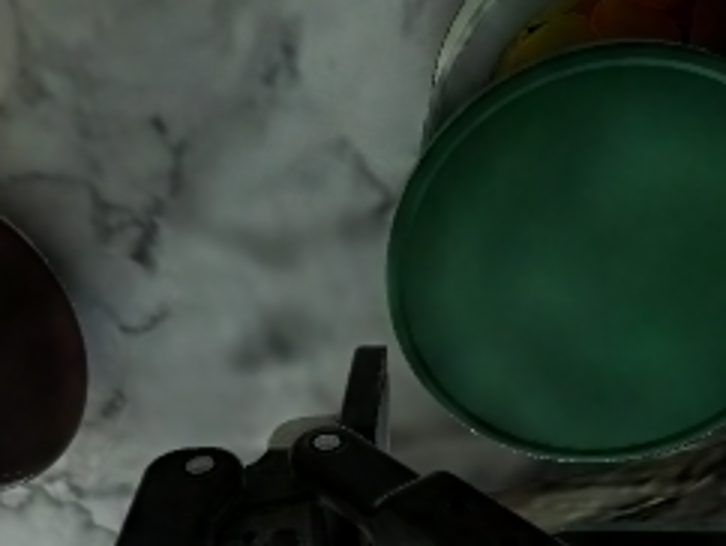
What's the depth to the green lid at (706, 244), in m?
0.129 metres
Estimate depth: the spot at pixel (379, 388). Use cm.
13.0 centimetres
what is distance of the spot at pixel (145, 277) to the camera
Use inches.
8.8 inches
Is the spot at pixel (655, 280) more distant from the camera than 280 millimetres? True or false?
false
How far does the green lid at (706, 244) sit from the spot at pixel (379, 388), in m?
0.068 metres
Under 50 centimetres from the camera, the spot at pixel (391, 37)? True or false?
true
